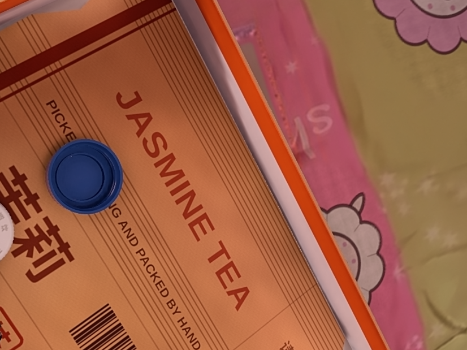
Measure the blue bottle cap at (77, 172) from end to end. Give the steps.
Actual span ≈ 3.3 cm
Endpoints: (49, 159), (119, 193)
Span in pixels = √((119 - 49)² + (193 - 159)²) = 78 px
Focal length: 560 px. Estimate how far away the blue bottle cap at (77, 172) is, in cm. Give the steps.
Depth = focal length × actual span / span in pixels = 560 × 3.3 / 78 = 23.7 cm
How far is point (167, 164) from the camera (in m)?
0.265
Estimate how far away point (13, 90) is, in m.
0.239
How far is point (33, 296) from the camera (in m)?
0.243
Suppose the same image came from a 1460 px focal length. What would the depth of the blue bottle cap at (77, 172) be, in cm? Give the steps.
Depth = focal length × actual span / span in pixels = 1460 × 3.3 / 78 = 61.8 cm
